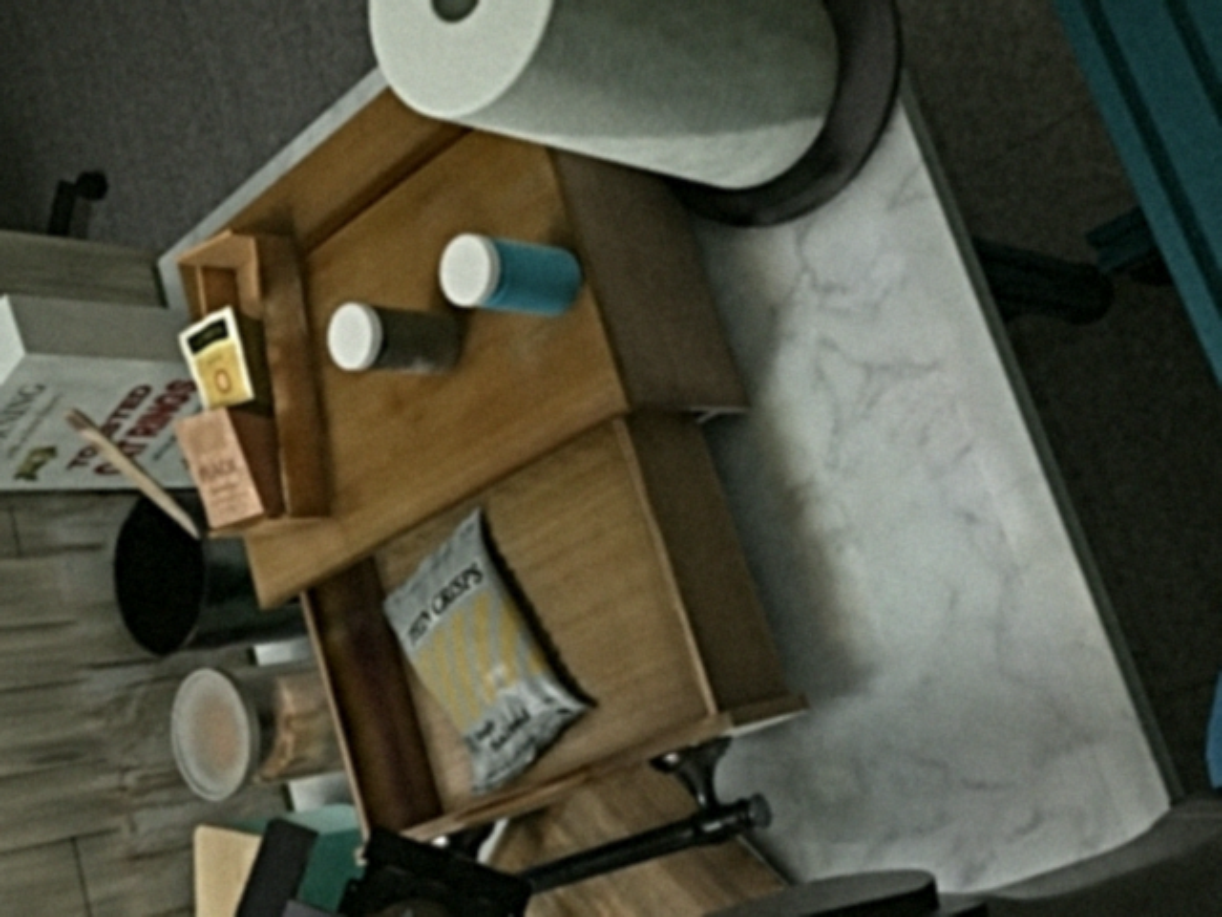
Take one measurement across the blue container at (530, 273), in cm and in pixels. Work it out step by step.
Actual size ≈ 4.2 cm
Opposite edges: (527, 313), (534, 244)
Apparent size = sqrt((534 - 527)^2 + (313 - 244)^2) = 69 px
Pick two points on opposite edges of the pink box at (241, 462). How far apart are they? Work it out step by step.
Actual size ≈ 6.6 cm
Opposite edges: (191, 473), (278, 455)
Apparent size = sqrt((278 - 191)^2 + (473 - 455)^2) = 89 px
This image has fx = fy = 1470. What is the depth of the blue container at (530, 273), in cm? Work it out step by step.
Distance from the camera = focal length * actual size / apparent size = 1470 * 4.2 / 69 = 89.5 cm
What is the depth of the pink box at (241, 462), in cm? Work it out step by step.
Distance from the camera = focal length * actual size / apparent size = 1470 * 6.6 / 89 = 109.0 cm
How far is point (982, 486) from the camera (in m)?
0.90
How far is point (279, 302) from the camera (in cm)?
108.8
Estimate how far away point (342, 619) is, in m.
1.15
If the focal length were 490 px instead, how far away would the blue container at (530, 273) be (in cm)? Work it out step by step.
Distance from the camera = focal length * actual size / apparent size = 490 * 4.2 / 69 = 29.8 cm
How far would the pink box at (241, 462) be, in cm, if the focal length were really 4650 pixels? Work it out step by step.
Distance from the camera = focal length * actual size / apparent size = 4650 * 6.6 / 89 = 344.8 cm
